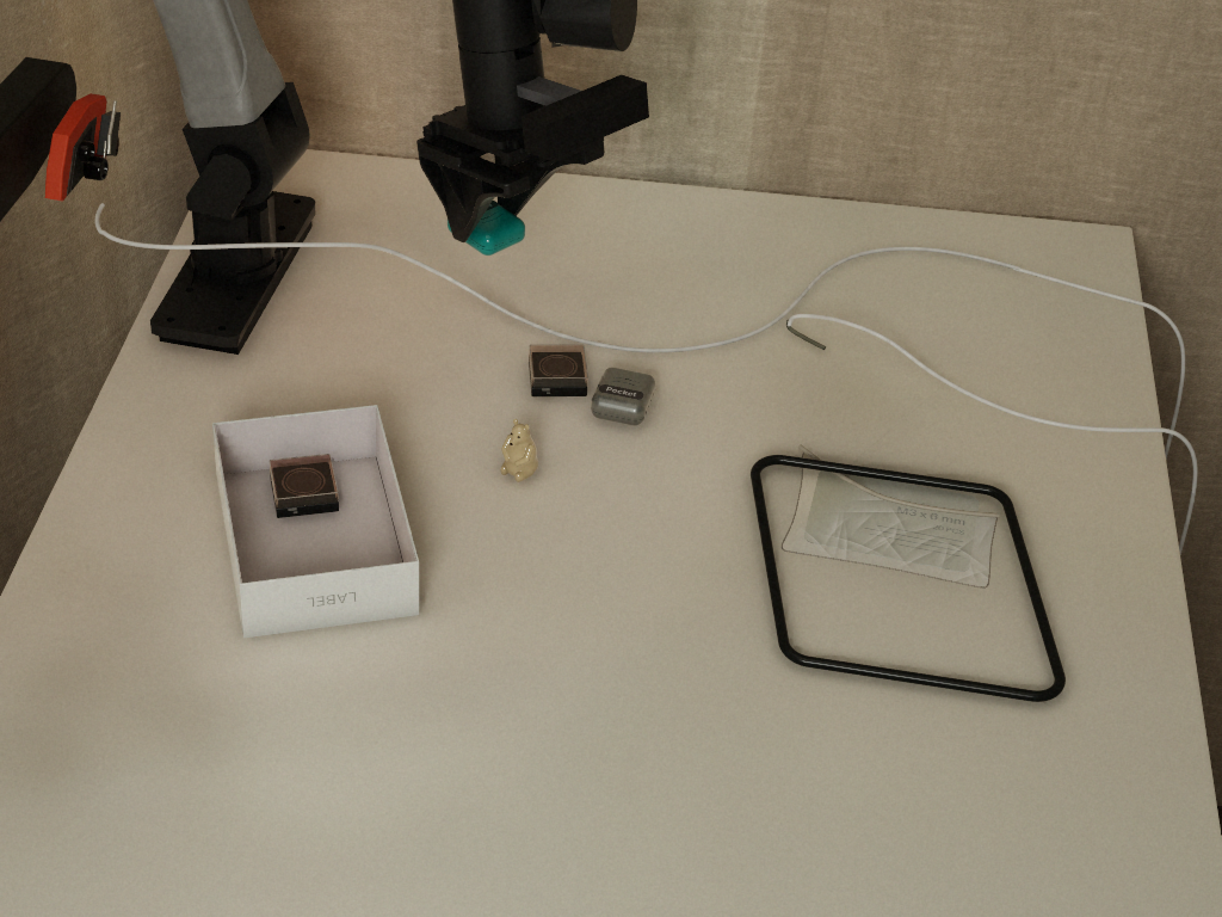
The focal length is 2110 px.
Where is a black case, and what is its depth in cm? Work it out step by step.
Position in the image: (319, 487)
Opposite edges: (272, 489), (336, 482)
Span in pixels = √((336 − 272)² + (489 − 482)²) = 64 px
Actual span ≈ 4.4 cm
Distance = focal length × actual span ÷ span in pixels = 2110 × 4.4 ÷ 64 = 145.1 cm
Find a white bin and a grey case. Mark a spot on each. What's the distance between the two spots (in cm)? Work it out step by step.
White bin: pixel (273, 562), depth ≈ 140.3 cm
Grey case: pixel (636, 394), depth ≈ 153.6 cm
Difference across the image ≈ 26.9 cm
Depth difference = 153.6 − 140.3 = 13.3 cm
Straight-line distance = √(difference across the image² + depth difference²) = √(26.9² + 13.3²) = 30.0 cm
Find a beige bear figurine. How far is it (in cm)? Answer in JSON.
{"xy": [522, 443], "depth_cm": 147.0}
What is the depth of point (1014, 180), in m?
1.786
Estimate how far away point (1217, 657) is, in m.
2.111
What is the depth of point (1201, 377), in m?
1.893
